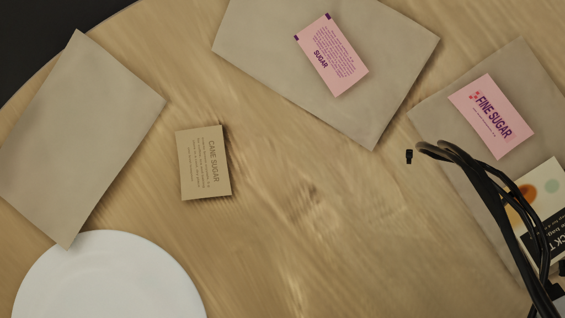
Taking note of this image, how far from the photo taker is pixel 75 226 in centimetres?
72.5

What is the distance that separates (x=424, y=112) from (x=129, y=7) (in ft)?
0.89

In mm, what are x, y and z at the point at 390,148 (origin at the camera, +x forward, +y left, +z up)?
(666, -87, 9)

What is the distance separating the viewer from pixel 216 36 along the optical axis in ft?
2.29

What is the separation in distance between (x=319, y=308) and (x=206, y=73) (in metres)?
0.22

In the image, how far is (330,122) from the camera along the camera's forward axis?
674mm

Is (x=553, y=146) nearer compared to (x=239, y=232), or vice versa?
(x=553, y=146)

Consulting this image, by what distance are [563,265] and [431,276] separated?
13.34 inches

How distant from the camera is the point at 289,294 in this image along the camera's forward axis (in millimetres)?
687

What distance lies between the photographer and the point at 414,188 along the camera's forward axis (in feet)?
2.17

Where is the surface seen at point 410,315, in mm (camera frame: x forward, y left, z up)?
(662, -102, -125)

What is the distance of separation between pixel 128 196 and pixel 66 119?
0.09 meters

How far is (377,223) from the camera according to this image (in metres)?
0.67

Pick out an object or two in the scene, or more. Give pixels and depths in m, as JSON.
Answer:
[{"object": "pink paper sugar packet", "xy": [324, 40], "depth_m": 0.672}, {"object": "beige paper", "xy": [72, 155], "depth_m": 0.733}, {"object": "small tan packet", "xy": [212, 167], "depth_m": 0.698}]

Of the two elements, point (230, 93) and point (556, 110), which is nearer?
point (556, 110)

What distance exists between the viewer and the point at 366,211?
671mm

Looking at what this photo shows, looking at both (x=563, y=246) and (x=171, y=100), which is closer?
(x=563, y=246)

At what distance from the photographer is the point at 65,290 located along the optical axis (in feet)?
2.38
